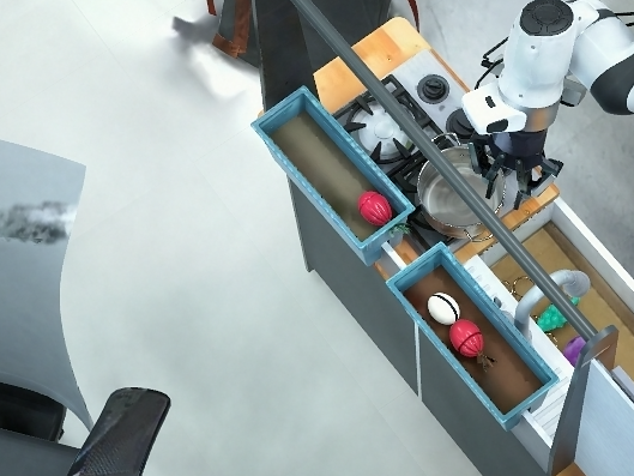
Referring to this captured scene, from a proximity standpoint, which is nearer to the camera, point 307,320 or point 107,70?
point 307,320

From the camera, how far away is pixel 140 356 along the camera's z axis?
341.8 centimetres

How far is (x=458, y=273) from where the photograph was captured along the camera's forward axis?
265.8cm

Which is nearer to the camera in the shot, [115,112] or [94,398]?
[94,398]

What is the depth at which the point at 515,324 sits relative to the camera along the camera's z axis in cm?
263.6

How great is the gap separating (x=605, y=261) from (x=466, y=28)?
918 millimetres

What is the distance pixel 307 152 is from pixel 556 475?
589 mm

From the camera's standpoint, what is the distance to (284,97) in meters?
2.822

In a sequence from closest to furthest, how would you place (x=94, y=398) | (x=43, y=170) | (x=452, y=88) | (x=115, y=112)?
(x=43, y=170), (x=452, y=88), (x=94, y=398), (x=115, y=112)

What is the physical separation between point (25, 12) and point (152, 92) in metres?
0.316

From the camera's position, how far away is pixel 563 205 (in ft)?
9.400

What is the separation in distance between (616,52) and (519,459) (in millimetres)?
706

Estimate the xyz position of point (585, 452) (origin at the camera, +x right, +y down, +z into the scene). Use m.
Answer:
(0.369, 0.295, 2.602)

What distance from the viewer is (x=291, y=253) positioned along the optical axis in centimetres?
347.4

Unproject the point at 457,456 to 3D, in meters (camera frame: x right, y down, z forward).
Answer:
(0.245, 0.381, 3.307)

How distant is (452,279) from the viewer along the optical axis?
2682 millimetres

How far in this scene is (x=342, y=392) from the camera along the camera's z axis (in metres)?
3.366
